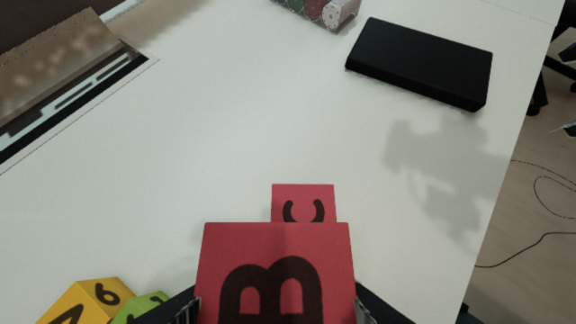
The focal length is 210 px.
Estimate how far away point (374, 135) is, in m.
0.31
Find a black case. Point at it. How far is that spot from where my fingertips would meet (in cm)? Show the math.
Where the fingertips would meet: at (278, 279), depth ≈ 9.1 cm
Black case: at (433, 76), depth ≈ 32.1 cm
Forward = object depth - fingertip depth = 32.1 - 9.1 = 23.0 cm
Right of the fingertips ≈ 22.3 cm
Down from the fingertips ≈ -17.8 cm
Total distance = sqrt(forward^2 + right^2 + down^2) = sqrt(23.0^2 + 22.3^2 + (-17.8)^2) = 36.6 cm
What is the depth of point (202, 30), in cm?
40.0
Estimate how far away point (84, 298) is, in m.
0.18
